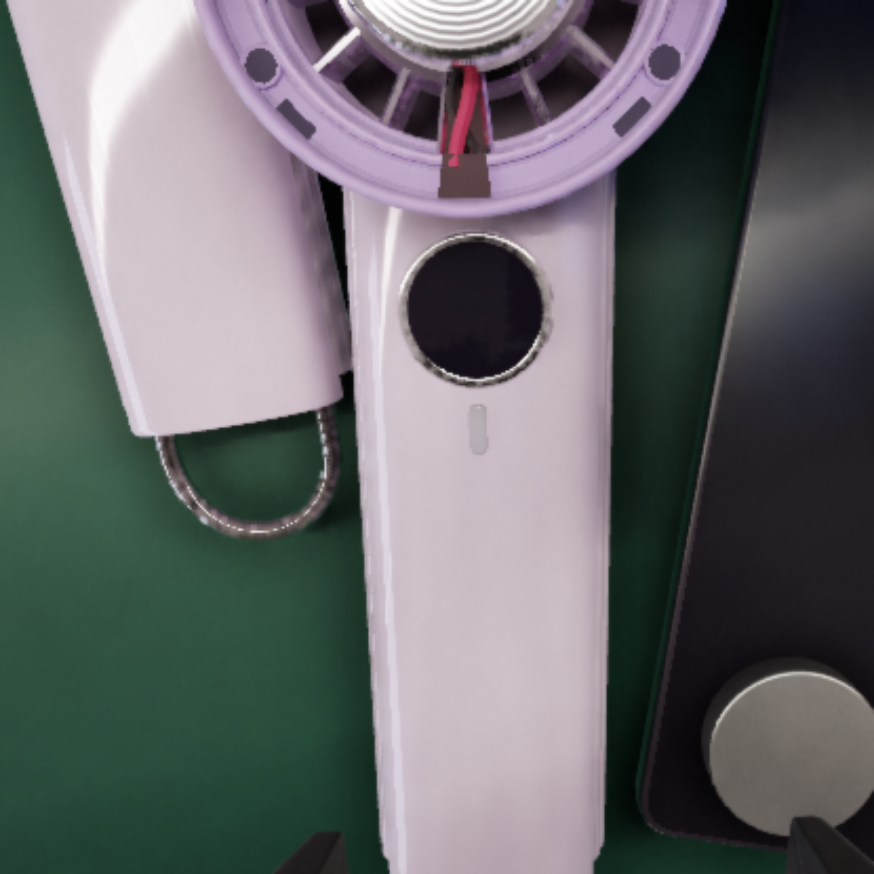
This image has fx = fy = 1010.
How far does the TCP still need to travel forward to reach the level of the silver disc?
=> 6.0 cm from the fingertips.
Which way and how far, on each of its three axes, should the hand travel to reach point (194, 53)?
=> Roughly 5.4 cm to the left, 7.9 cm up and 7.6 cm forward.
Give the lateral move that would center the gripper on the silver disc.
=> Probably 3.8 cm to the right.
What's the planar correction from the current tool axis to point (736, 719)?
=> To line the gripper up with point (736, 719) in its own frame, it should move 3.0 cm to the right and 2.5 cm down.
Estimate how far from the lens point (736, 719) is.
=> About 17.4 cm from the camera.
